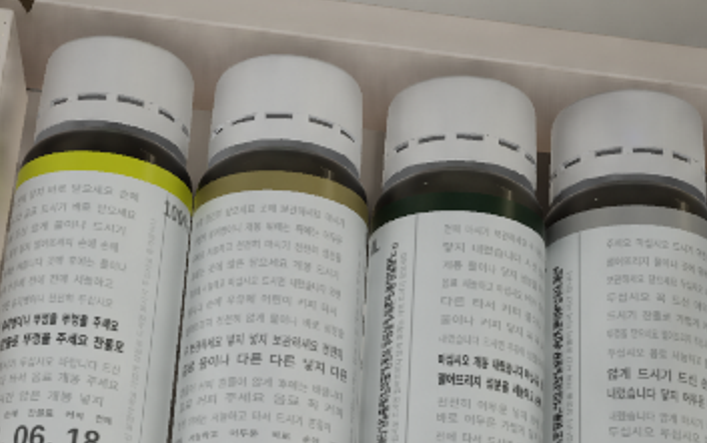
What distance is the spot at x=41, y=437 from the camera at?
1. 34.4 centimeters
2. 16.5 centimeters
3. 71.6 centimeters
4. 149.1 centimeters
=> 2. 16.5 centimeters
Quick check: how far is the spot at x=617, y=145 from the spot at x=379, y=251?
1. 3.6 centimeters
2. 2.3 centimeters
=> 1. 3.6 centimeters
The spot at x=41, y=437 and the spot at x=303, y=295: distance?
1. 1.3 centimeters
2. 3.7 centimeters
3. 0.7 centimeters
4. 2.2 centimeters
=> 2. 3.7 centimeters
Where along the depth axis is the spot at x=271, y=233, counting from the camera?
1. 17.9 centimeters
2. 31.0 centimeters
=> 1. 17.9 centimeters
Depth estimate for the spot at x=379, y=251, please.
1. 18.8 centimeters
2. 12.0 centimeters
3. 29.6 centimeters
=> 1. 18.8 centimeters
How much distance separates the camera from the spot at x=303, y=295?
1. 17.7 centimeters
2. 27.5 centimeters
=> 1. 17.7 centimeters
